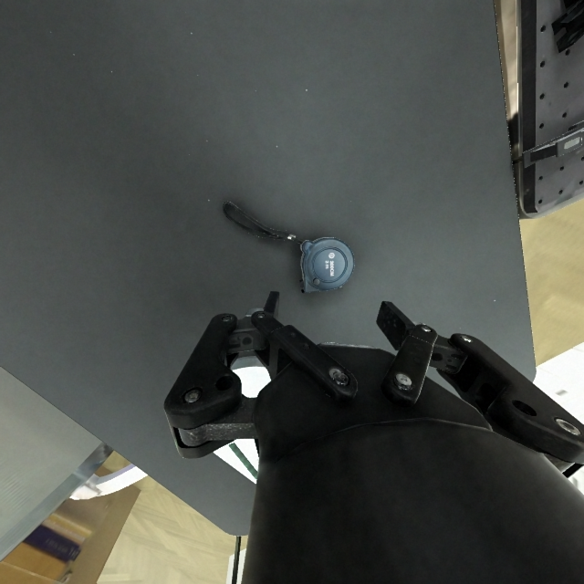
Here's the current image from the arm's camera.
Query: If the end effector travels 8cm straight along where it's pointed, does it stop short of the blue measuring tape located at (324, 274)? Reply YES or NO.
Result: NO
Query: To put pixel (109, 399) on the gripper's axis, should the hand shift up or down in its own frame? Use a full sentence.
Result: To aim directly at pixel (109, 399), the end effector must shift, in its own frame, down.
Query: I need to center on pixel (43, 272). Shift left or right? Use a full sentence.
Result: To reach pixel (43, 272), the hand has to go left.
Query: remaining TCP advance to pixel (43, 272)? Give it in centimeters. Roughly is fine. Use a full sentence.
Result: Projected onto the approach axis, the distance from the fingertips to pixel (43, 272) comes to 4cm.
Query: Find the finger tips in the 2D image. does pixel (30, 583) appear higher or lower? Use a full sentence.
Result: In the 2D image, pixel (30, 583) appears lower than the finger tips.
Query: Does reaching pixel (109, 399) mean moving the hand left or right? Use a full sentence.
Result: In this image, pixel (109, 399) sits on the gripper's left.
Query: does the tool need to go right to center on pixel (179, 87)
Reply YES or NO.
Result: NO
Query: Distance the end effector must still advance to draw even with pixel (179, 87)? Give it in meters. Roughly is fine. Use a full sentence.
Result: The fingertips would draw even with pixel (179, 87) after a forward move of 0.08m.
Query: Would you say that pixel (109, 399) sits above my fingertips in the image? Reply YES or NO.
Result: NO.
